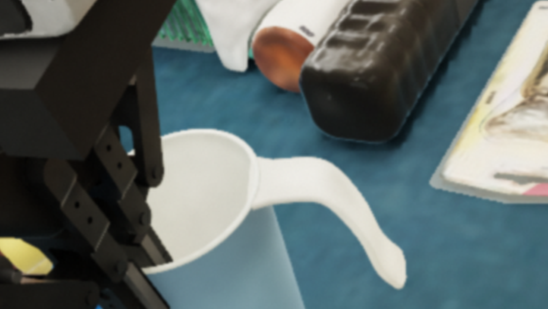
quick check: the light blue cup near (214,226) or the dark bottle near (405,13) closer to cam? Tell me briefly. The light blue cup is closer to the camera.
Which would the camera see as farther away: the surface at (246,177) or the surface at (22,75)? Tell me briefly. The surface at (246,177), by depth.
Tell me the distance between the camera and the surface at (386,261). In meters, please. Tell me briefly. The surface at (386,261) sits about 0.425 metres away.
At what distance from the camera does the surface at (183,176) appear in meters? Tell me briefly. Close to 0.452 metres.
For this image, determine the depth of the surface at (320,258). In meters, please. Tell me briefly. Estimated at 0.626 metres.
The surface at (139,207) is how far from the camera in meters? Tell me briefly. Its depth is about 0.375 metres.
